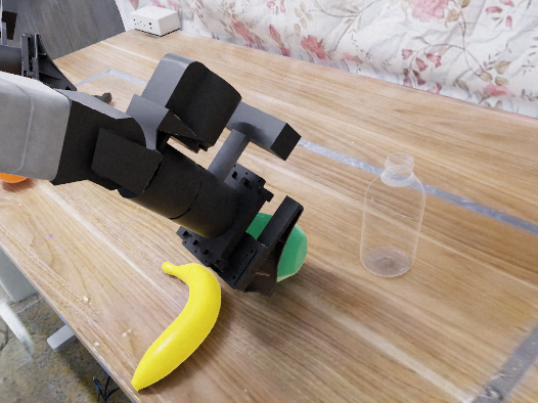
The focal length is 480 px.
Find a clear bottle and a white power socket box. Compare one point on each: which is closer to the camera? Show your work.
Clear bottle: pixel (384, 228), depth ≈ 49.2 cm
White power socket box: pixel (145, 18), depth ≈ 127.5 cm
Compare the depths: 49.2 < 127.5
Closer to the camera: clear bottle
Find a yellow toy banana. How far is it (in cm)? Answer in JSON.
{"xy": [152, 371], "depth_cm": 46.9}
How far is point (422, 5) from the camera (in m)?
0.761
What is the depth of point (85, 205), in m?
0.739
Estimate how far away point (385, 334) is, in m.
0.488
